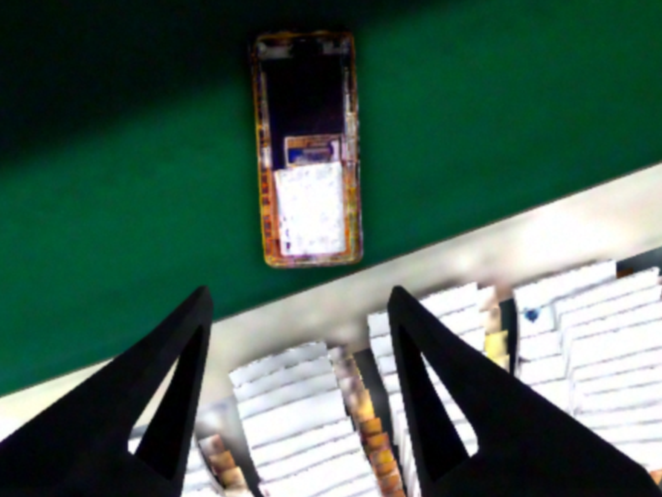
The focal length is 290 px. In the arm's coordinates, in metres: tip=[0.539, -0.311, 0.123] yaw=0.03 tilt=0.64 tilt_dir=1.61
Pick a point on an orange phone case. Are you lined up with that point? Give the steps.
Orange phone case: pixel (282, 73)
Spot straight below the gripper: (300, 275)
Gap right in the image ≈ -0.009 m
Gap up in the image ≈ 0.107 m
Image right, in the arm's axes = (cos(yaw), sin(yaw)) = (cos(0.03), sin(0.03)) = (1.000, 0.030)
Image up, in the arm's axes = (-sin(yaw), cos(yaw)) = (-0.030, 1.000)
Move = gap right · image right + gap up · image up = -0.009 · (1.000, 0.030) + 0.107 · (-0.030, 1.000) = (-0.012, 0.107) m
New position = tip + move = (0.539, -0.311) + (-0.012, 0.107) = (0.527, -0.204) m
Length of the move = √((-0.012)² + 0.107²) = 0.108 m
Lined up (within 0.02 m)? 0.108 ≥ 0.02, so no
